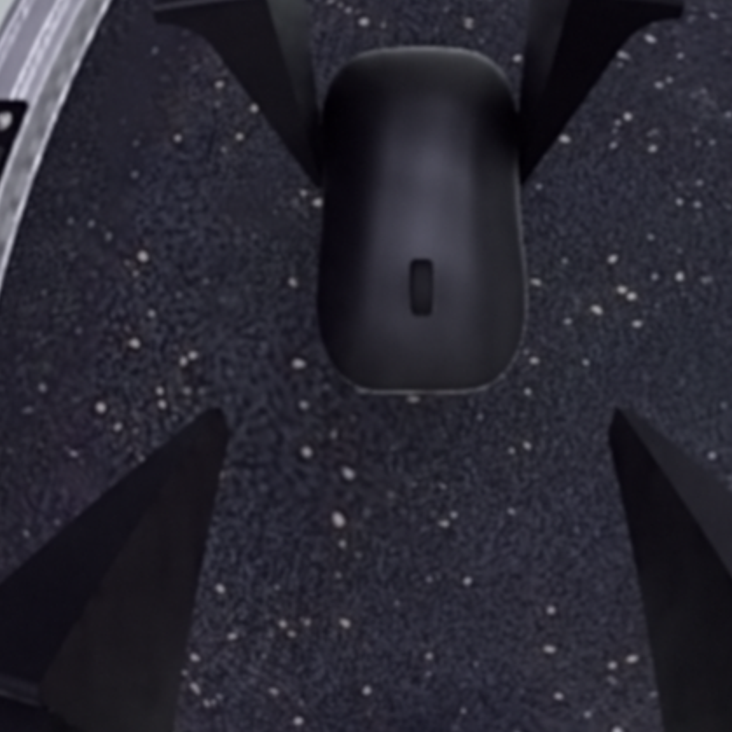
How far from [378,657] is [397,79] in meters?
0.292

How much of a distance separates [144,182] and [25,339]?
0.130 metres

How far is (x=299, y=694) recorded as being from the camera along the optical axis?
314mm

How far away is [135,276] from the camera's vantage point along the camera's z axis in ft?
1.147

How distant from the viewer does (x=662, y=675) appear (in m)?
0.095

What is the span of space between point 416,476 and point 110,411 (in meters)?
0.186

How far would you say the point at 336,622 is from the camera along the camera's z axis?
31.7 centimetres

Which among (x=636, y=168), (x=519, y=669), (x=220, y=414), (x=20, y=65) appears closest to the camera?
(x=220, y=414)

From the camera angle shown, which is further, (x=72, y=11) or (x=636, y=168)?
(x=72, y=11)

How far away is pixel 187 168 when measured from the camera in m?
0.354

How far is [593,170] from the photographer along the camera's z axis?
13.00 inches

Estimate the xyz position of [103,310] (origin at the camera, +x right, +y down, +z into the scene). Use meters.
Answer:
(-0.164, -0.033, 0.349)

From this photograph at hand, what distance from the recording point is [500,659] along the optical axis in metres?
0.306

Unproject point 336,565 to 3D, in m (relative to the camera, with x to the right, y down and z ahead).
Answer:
(-0.018, 0.111, 0.321)

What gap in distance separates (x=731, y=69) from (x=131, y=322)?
0.439 metres

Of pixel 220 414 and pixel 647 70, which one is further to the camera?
pixel 647 70

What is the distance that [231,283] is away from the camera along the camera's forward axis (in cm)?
34.3
